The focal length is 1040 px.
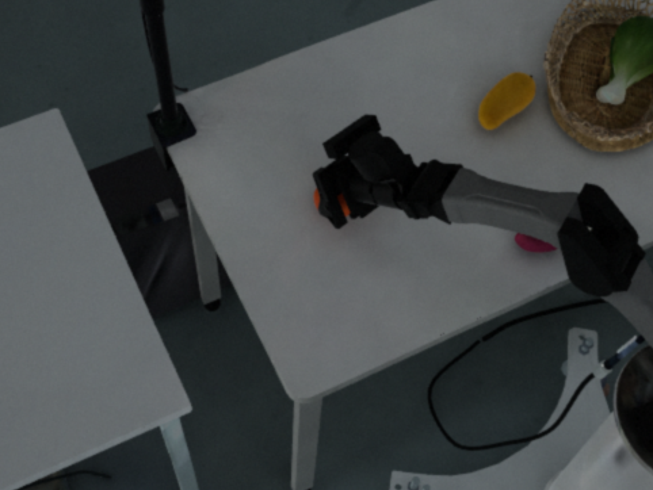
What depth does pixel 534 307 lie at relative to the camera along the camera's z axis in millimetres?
2493

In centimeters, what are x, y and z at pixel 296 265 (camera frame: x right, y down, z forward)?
(-4.9, 3.4, 168.1)

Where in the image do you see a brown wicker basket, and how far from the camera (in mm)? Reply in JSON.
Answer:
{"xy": [577, 48], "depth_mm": 1898}

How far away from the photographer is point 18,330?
1.609m

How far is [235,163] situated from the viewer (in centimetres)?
176.8

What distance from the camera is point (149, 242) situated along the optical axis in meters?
2.127

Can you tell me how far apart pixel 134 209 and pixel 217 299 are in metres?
0.431

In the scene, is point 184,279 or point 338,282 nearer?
point 338,282

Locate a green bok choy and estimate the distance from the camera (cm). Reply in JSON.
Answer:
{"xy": [636, 50], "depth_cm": 182.4}

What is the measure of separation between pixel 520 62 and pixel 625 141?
0.785ft

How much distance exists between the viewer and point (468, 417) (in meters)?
2.360

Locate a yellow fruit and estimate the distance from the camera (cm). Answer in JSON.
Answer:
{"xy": [496, 113], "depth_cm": 178.9}

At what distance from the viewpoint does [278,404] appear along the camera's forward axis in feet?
7.731

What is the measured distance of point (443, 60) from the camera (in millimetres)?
1888

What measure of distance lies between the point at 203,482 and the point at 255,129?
0.864 m

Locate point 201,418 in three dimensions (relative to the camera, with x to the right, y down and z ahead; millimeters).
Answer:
(-279, 387, 2333)

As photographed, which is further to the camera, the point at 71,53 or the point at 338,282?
the point at 71,53

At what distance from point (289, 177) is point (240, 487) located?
2.701 ft

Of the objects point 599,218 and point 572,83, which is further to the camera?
point 572,83

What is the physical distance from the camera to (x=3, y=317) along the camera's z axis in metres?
1.619
